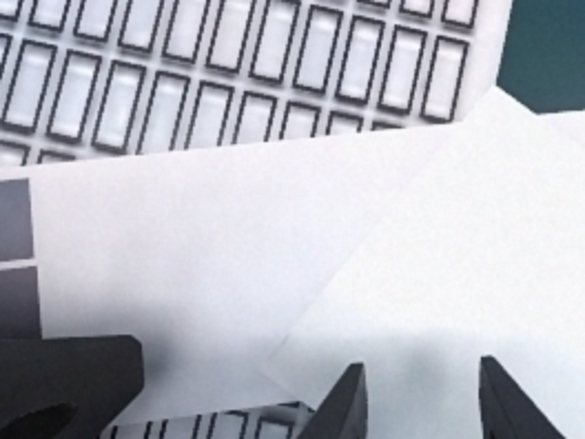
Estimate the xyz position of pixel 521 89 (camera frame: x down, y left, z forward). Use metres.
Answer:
(-0.041, -0.073, 0.124)

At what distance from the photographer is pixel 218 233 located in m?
0.149

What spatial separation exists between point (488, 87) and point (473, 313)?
0.230 feet

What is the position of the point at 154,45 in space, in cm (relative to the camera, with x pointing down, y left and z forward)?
(-5.4, 3.7, 15.4)

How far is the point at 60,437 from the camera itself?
0.116m

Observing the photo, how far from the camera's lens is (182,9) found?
0.497ft

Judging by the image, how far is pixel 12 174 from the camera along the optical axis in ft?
0.543

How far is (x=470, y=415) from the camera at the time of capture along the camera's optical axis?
0.421 ft

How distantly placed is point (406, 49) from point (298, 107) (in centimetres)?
3.8

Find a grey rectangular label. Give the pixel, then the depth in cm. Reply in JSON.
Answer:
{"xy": [7, 205], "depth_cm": 16.5}

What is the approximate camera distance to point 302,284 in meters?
0.142

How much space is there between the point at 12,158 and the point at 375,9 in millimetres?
117

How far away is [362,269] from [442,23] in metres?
0.080

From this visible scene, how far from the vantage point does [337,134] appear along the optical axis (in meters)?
0.139

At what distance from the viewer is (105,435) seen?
16.1cm
